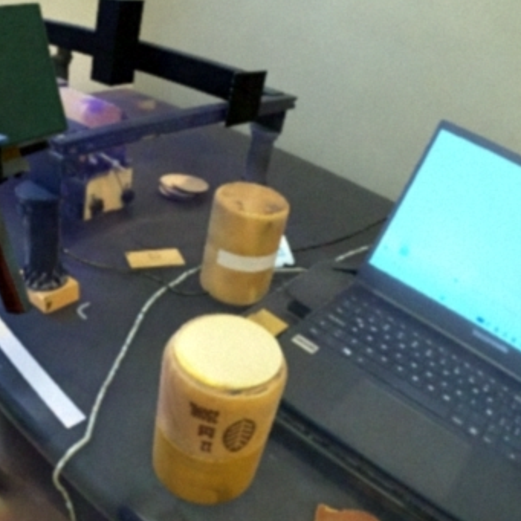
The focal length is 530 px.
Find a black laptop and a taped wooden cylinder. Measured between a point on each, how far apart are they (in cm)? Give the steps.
Black laptop: at (466, 291), depth ≈ 58.5 cm
Taped wooden cylinder: at (258, 217), depth ≈ 54.5 cm
Offset in the image plane ≈ 25.5 cm
Depth offset = 58.5 - 54.5 = 4.0 cm
Distance = sqrt(offset in the image plane^2 + depth offset^2) = sqrt(25.5^2 + 4.0^2) = 25.8 cm
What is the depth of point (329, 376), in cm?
50.0
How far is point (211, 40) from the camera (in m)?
1.11
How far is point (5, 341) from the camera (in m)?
0.49
